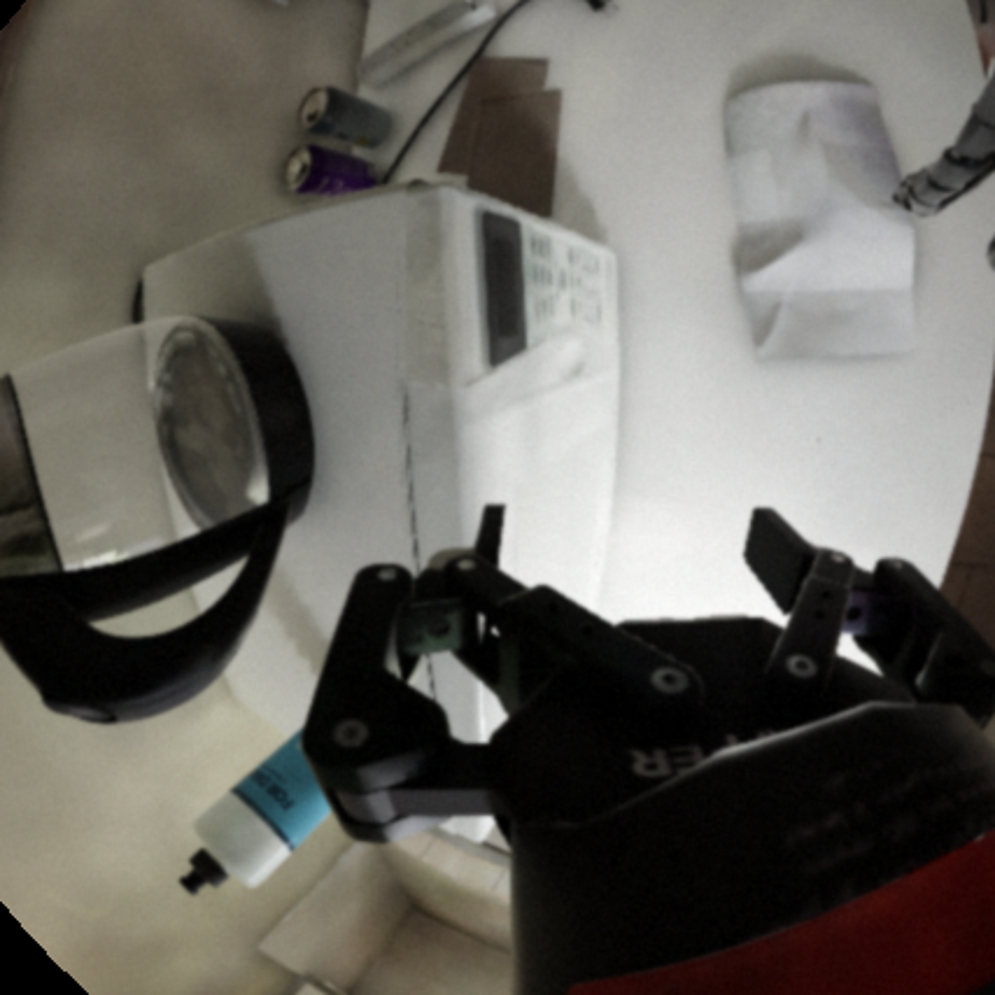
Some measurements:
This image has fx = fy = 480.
[request] Sideways and up-down adjustment to point the claw at the white paper towel at <786, 185>?
[reply] Right by 20.5 cm / up by 20.4 cm.
[request] What left-right and up-down translation of the end effector aligns it with the surface at <786, 108>, leaving depth alone?
[reply] Right by 20.6 cm / up by 28.5 cm.
[request] Find the distance between the white paper towel at <786, 185> and the camera.
[reply] 36.7 cm.
[request] Figure out the distance from the fingertips to the surface at <222, 304>.
[reply] 31.2 cm.
[request] How far must you still advance to be level with the surface at <618, 520>?
[reply] 34.1 cm.
[request] My hand camera: how far up or down to the surface at <618, 520> from my aim?
[reply] Down by 16.7 cm.
